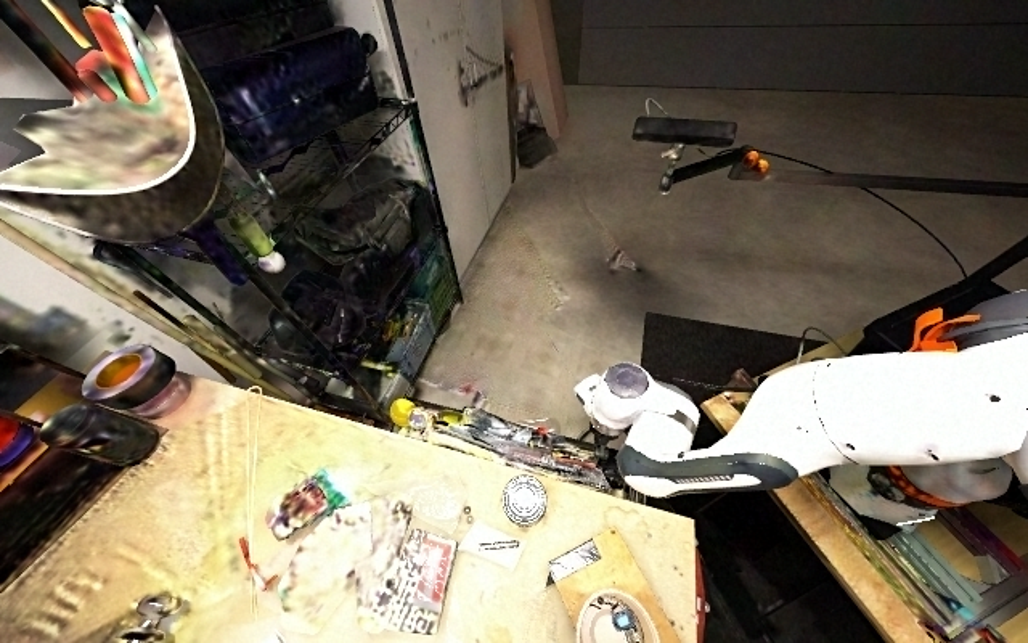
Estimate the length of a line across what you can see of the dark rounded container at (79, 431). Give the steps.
Real span: about 9.7 cm
Edges: (94, 458), (107, 410)
Span in pixels = sqrt((107 - 94)^2 + (458 - 410)^2) = 50 px
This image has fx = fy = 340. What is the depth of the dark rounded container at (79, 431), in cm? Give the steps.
Distance = focal length * real span / span in pixels = 340 * 9.7 / 50 = 66.0 cm
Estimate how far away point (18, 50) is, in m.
0.738
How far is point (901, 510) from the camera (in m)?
0.642
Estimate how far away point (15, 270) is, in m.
0.785
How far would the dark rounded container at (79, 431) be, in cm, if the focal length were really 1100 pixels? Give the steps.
Distance = focal length * real span / span in pixels = 1100 * 9.7 / 50 = 213.4 cm
